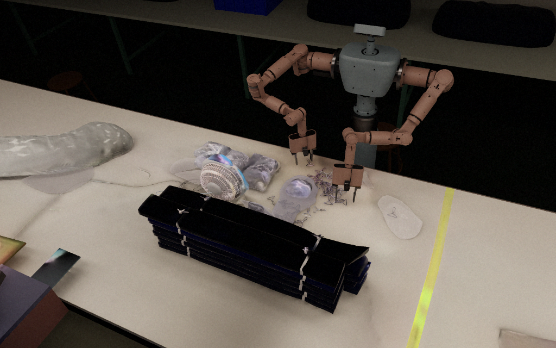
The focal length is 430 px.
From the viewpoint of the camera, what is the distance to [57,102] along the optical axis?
3.188 meters

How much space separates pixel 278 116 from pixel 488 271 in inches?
103.60

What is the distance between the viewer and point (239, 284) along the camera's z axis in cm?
194.8

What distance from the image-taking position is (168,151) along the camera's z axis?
2.673 meters

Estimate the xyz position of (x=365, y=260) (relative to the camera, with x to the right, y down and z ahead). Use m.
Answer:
(0.365, 0.360, 1.793)

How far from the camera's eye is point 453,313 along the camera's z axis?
1.773 metres

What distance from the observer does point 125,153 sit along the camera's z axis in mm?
2691

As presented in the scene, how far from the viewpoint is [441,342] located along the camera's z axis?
168.9 cm

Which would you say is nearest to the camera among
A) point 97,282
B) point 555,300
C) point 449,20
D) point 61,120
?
point 555,300

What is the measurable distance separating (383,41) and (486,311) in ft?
7.871

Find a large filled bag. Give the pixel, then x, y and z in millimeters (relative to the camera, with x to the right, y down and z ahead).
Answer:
[88,143], at (-1130, -183, 2575)

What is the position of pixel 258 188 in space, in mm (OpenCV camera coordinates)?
(-105, 81, 2342)

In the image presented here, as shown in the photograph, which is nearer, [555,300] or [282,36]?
[555,300]

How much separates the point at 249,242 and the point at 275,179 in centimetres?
68.9

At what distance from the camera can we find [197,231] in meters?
1.860

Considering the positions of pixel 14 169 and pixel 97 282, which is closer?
pixel 97 282

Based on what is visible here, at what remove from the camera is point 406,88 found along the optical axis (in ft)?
11.740

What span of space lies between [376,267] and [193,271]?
2.775 feet
